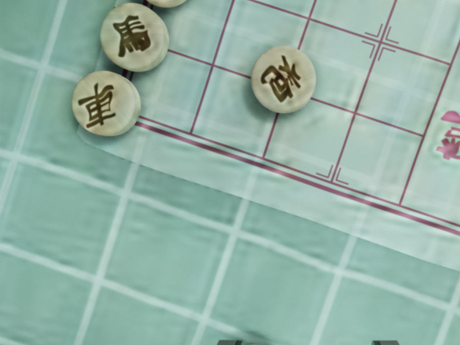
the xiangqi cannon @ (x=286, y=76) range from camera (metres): 0.20
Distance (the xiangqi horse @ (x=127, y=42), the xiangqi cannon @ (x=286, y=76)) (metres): 0.06
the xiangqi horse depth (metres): 0.20
